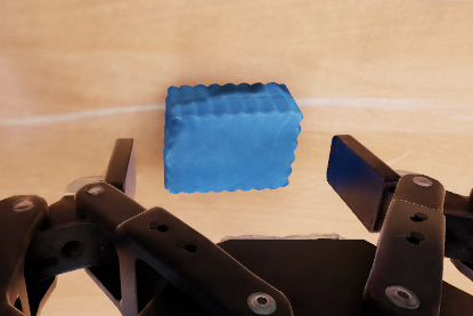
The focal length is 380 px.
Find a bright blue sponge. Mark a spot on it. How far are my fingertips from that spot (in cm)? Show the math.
Where the fingertips would meet: at (228, 148), depth ~ 16.6 cm
Bright blue sponge: at (247, 127), depth ~ 17.1 cm
Ahead = object depth - fingertip depth = 17.1 - 16.6 = 0.5 cm
Right of the fingertips ~ 0.9 cm
Down from the fingertips ~ -0.9 cm
Straight-line distance = sqrt(ahead**2 + right**2 + down**2) = sqrt(0.5**2 + 0.9**2 + (-0.9)**2) = 1.4 cm
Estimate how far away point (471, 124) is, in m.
0.21
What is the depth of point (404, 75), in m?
0.19
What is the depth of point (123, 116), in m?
0.20
